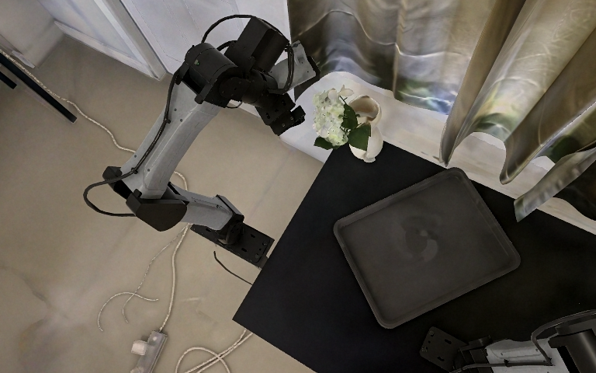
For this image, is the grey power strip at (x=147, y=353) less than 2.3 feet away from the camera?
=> No.
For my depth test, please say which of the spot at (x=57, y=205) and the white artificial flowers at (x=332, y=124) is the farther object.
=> The spot at (x=57, y=205).
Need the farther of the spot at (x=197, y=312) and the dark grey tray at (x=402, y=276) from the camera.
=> The spot at (x=197, y=312).
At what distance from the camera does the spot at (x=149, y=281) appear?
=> 6.0 feet.
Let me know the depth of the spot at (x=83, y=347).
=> 5.8 feet.
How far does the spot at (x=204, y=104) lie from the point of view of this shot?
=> 2.0 feet.
